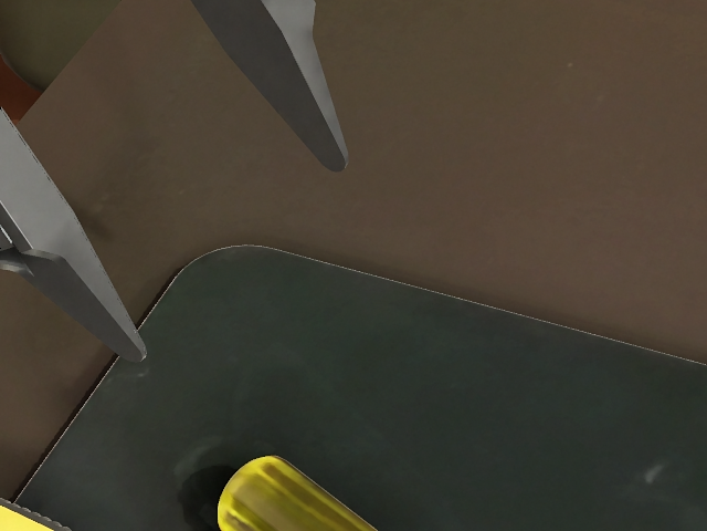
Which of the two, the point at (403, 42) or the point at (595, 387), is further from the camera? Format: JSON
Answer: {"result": "point at (403, 42)"}
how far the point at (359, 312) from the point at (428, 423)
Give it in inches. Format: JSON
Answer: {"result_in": 1.7}
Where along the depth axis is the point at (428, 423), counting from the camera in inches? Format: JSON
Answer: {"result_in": 24.3}
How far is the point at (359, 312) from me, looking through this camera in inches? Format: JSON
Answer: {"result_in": 25.4}
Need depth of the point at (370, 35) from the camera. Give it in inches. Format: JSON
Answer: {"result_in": 29.0}
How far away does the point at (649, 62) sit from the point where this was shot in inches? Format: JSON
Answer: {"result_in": 28.4}
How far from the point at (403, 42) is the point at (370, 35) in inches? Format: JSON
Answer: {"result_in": 0.4}
